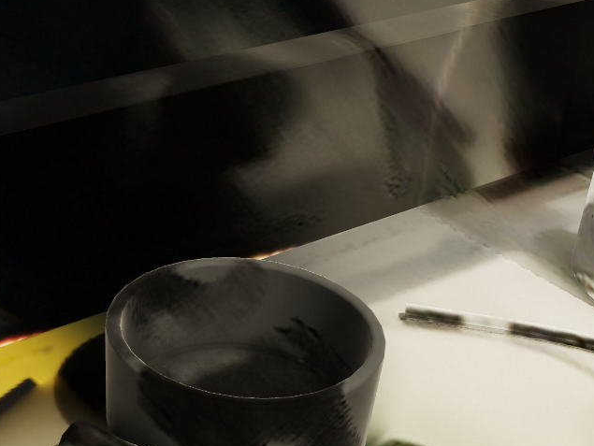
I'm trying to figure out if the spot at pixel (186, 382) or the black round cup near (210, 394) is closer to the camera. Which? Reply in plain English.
From the camera's viewpoint, the closer of the spot at pixel (186, 382) and the black round cup near (210, 394) is the black round cup near (210, 394).

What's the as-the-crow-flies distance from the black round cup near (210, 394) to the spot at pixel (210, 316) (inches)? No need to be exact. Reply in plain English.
Going straight from the black round cup near (210, 394) to the spot at pixel (210, 316) covers 2 inches.

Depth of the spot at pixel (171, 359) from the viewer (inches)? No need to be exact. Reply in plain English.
The camera is separated from the spot at pixel (171, 359) by 11 inches.

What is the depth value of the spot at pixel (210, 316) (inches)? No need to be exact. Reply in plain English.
Along the camera's viewing axis, the spot at pixel (210, 316) is 11 inches out.

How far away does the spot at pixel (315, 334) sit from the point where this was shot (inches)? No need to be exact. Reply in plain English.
The spot at pixel (315, 334) has a depth from the camera of 11 inches.

